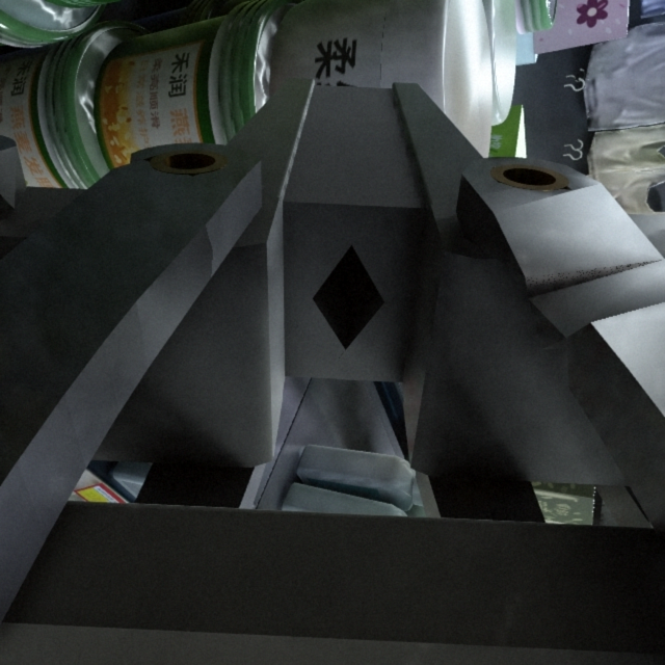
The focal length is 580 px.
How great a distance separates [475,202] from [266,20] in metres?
0.230

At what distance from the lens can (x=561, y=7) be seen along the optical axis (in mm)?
687

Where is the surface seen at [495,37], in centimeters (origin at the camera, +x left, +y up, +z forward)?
(-8.0, 14.6, 28.6)

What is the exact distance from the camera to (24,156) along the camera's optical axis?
288 millimetres

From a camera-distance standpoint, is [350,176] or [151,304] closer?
[151,304]

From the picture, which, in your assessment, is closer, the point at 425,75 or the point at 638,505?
the point at 638,505

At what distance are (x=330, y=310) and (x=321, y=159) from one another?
0.017 metres

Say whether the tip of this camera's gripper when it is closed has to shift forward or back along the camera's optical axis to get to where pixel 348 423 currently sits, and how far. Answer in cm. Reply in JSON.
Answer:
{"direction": "forward", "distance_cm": 70.6}

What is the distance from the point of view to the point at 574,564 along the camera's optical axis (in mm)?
22

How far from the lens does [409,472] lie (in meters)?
0.634

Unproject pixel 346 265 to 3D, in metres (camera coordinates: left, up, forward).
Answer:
(-0.002, 0.009, 0.081)

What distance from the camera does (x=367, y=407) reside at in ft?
2.861

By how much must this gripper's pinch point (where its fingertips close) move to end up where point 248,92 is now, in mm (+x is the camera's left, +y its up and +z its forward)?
(36, 62, 124)

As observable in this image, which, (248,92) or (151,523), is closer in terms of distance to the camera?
(151,523)

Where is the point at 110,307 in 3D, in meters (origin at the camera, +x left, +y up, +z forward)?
(0.010, 0.001, 0.027)

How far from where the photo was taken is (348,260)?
0.268ft

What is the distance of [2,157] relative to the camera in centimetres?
4.6

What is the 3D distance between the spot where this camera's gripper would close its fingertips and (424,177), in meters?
0.049

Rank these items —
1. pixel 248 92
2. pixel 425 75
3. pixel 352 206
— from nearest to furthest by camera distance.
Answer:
pixel 352 206
pixel 425 75
pixel 248 92

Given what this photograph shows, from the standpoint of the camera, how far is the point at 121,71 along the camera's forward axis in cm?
26.4

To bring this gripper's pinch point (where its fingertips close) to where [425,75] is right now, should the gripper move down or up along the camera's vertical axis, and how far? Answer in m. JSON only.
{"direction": "up", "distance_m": 0.057}

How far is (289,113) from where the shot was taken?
0.079 meters

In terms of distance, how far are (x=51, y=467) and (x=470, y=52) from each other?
253 mm

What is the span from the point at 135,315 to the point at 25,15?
0.905ft

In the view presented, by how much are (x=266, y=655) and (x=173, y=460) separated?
0.131 ft

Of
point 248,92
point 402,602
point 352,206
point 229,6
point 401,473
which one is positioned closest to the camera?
point 402,602

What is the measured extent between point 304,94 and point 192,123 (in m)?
0.174
